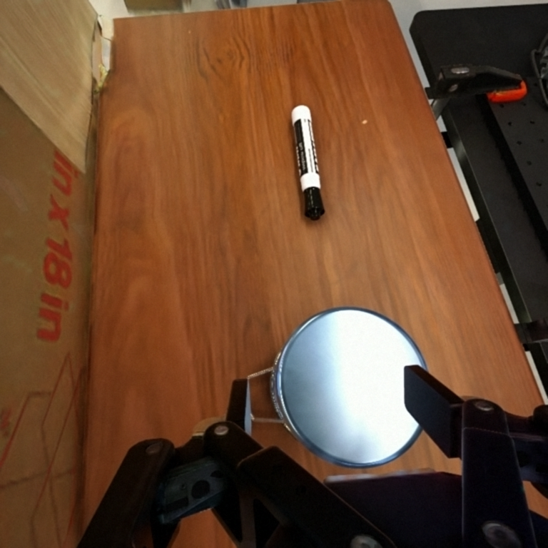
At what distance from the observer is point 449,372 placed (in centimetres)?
26.2

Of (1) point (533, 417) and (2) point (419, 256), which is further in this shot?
(2) point (419, 256)

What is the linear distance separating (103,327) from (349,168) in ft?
0.861

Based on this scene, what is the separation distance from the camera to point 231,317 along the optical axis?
274 millimetres

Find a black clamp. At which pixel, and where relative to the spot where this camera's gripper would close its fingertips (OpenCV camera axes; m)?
[465,84], offset (0.175, -0.250, 0.182)

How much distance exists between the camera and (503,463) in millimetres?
80

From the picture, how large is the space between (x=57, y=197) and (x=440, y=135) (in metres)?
0.360

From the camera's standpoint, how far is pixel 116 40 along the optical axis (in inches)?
14.94

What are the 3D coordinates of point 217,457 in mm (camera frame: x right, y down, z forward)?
(-17, 54, 98)

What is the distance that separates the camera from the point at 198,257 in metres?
0.291

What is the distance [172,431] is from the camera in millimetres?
245

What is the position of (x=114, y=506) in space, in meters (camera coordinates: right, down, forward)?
(-0.038, 0.055, 0.079)

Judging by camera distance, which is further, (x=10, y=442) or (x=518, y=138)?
(x=518, y=138)

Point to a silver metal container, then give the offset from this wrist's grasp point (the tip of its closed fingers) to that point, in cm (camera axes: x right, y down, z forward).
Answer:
[339, 388], offset (1.3, 1.2, 2.7)

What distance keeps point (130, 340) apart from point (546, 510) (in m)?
0.324

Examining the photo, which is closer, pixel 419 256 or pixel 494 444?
pixel 494 444

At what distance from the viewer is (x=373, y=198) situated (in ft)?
1.030

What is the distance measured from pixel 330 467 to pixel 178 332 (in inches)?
5.95

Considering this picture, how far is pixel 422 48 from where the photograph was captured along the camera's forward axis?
0.416 meters
